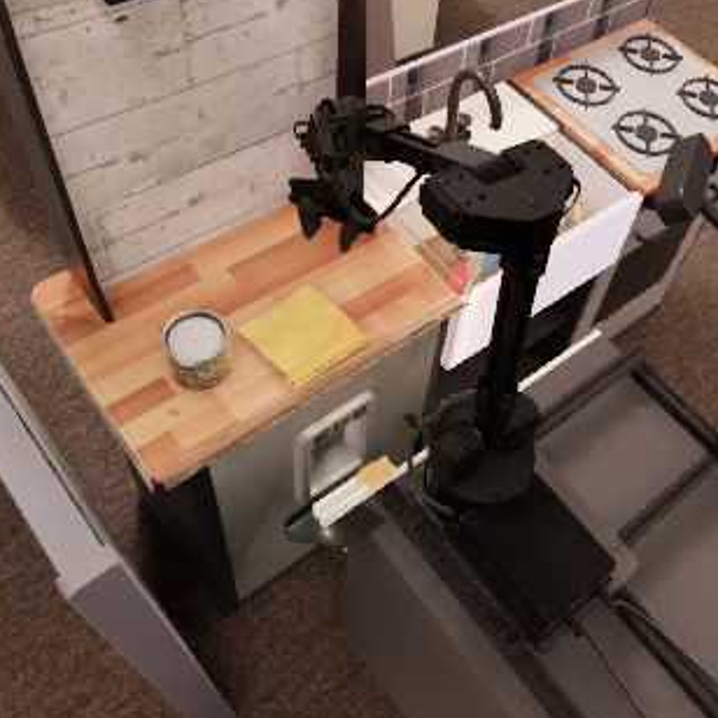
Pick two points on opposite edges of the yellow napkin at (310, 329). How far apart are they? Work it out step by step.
True span: about 9.8 cm
Opposite edges: (268, 358), (340, 310)
Span in pixels = sqrt((340 - 268)^2 + (358 - 310)^2) = 87 px
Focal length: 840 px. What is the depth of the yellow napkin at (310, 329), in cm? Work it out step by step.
Distance = focal length * true span / span in pixels = 840 * 9.8 / 87 = 94.6 cm
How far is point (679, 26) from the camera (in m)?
2.37
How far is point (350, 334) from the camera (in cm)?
92.4
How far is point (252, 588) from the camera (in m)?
1.23
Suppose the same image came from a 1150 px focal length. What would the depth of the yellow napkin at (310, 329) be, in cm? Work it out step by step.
Distance = focal length * true span / span in pixels = 1150 * 9.8 / 87 = 129.5 cm
